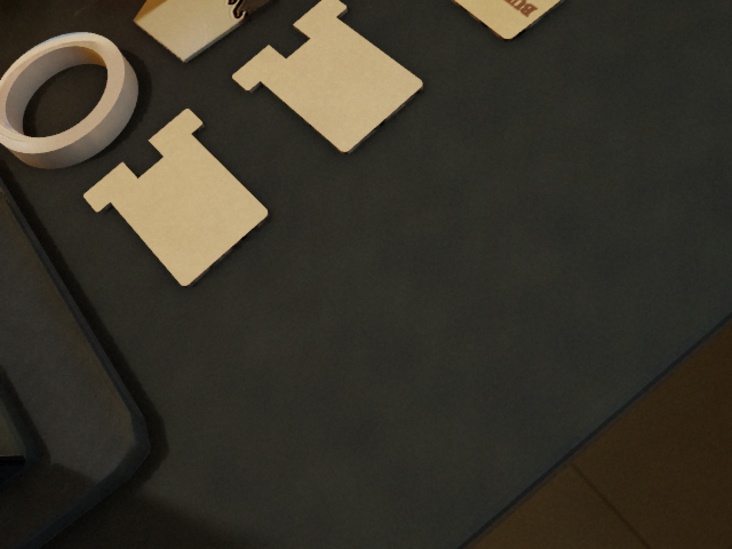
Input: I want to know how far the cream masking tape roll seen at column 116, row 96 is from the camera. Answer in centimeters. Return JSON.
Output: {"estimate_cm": 47.8}
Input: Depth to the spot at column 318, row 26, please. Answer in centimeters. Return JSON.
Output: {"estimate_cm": 48.5}
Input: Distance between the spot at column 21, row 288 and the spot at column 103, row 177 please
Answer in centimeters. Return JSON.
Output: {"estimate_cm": 8.7}
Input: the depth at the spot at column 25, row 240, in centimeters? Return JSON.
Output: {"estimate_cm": 44.4}
